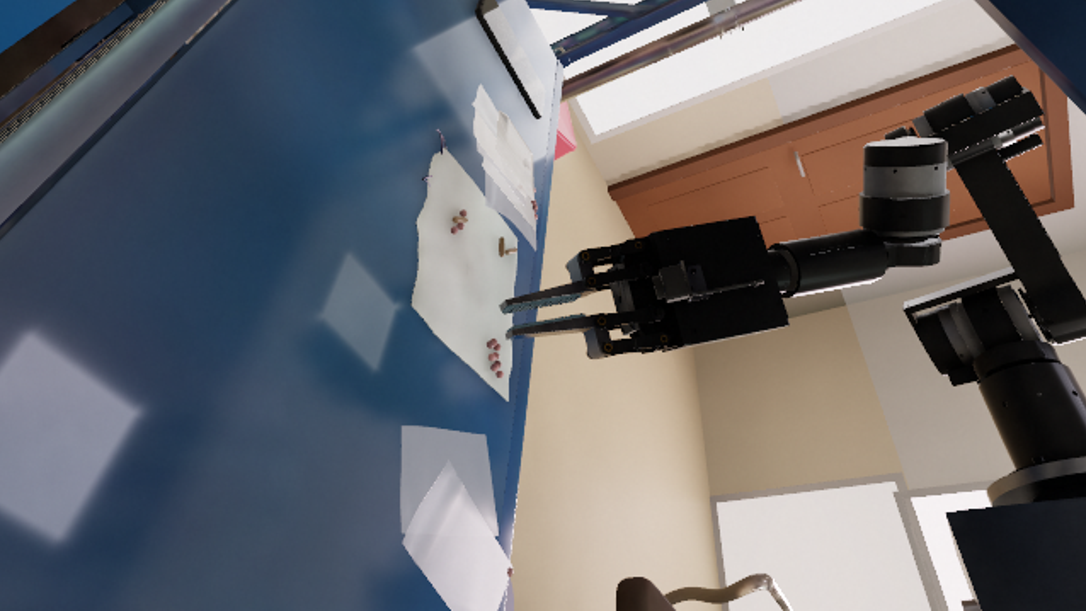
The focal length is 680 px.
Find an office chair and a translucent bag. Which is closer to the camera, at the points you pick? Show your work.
Office chair: at (637, 589), depth ~ 145.2 cm
Translucent bag: at (457, 542), depth ~ 41.9 cm
Compare the depths: 41.9 < 145.2
Closer to the camera: translucent bag
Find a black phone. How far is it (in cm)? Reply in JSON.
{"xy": [497, 38], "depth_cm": 77.7}
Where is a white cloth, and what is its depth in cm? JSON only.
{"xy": [451, 300], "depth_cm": 51.9}
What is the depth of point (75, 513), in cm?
24.4
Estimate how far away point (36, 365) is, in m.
0.25
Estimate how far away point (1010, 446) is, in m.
0.79
